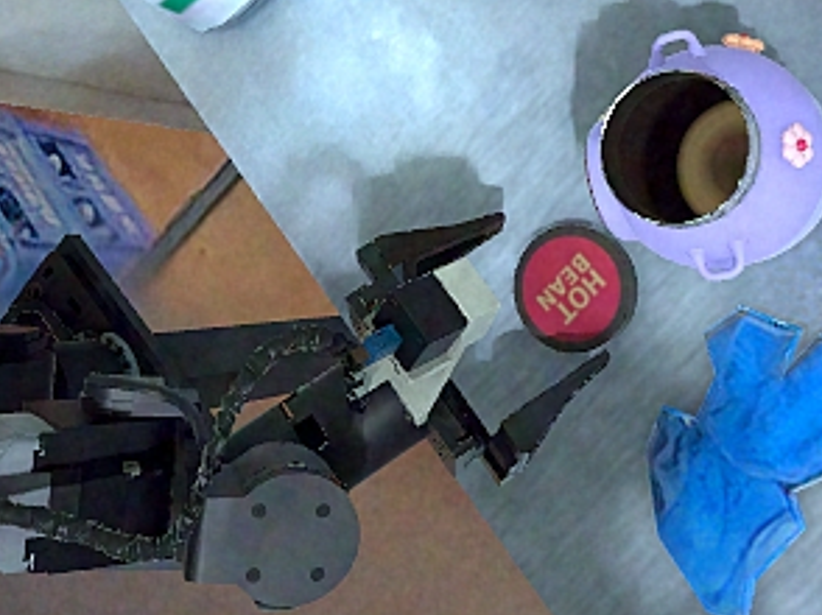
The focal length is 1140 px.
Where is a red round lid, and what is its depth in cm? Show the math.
Pixel: (580, 280)
Edge pixels: (575, 227), (575, 351)
Apparent size = 351 - 227 = 124 px
Actual size ≈ 6.9 cm
Depth = focal length · actual size / apparent size = 1140 · 6.9 / 124 = 63.4 cm
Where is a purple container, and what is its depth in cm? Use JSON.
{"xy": [717, 124], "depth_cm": 60.6}
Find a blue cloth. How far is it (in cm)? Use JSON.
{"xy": [792, 437], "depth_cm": 57.7}
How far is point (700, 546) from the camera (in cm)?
59.6
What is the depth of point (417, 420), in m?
0.55
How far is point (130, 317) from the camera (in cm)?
78.4
